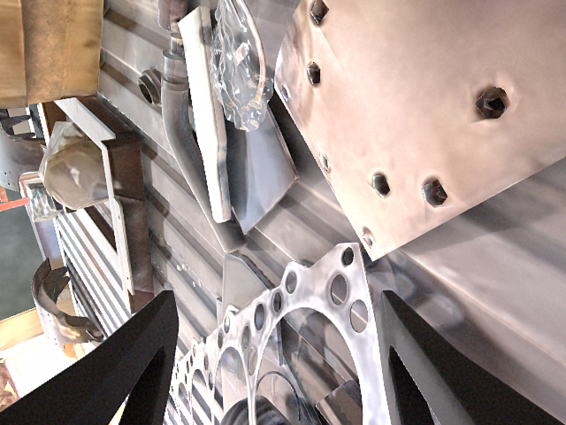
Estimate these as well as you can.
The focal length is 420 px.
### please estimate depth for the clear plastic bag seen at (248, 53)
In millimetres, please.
I'd say 263 millimetres.

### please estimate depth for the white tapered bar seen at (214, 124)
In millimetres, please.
I'd say 380 millimetres.

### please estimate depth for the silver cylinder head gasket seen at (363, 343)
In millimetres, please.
I'd say 279 millimetres.

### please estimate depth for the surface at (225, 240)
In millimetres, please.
I'd say 430 millimetres.

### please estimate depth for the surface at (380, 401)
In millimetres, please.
I'd say 258 millimetres.

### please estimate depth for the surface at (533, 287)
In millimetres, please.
I'd say 223 millimetres.

